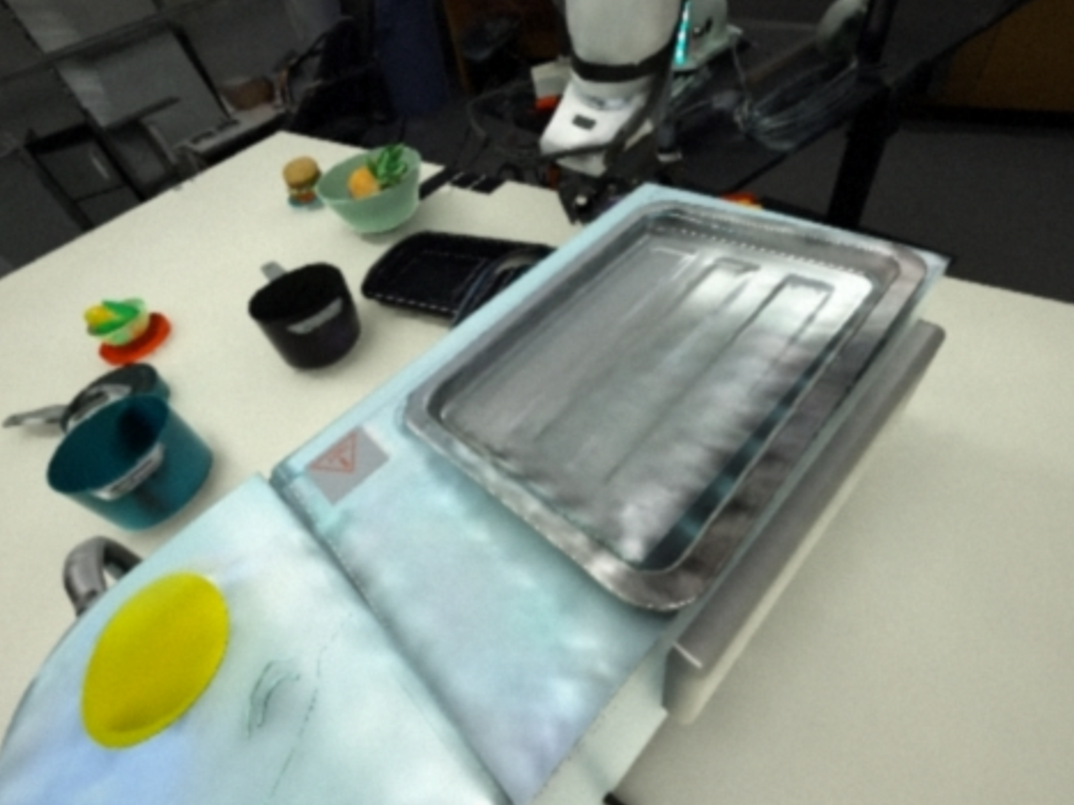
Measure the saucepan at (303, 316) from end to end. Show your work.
True size ≈ 12.5 cm
Endpoints: (251, 316), (361, 316)
Apparent size = 361 - 251 = 110 px
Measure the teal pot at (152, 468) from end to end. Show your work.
True size ≈ 14.7 cm
Endpoints: (69, 420), (195, 496)
Apparent size = √((195 - 69)² + (496 - 420)²) = 147 px
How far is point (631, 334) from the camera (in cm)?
27.5
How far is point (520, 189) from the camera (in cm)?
83.1
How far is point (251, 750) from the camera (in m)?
0.166
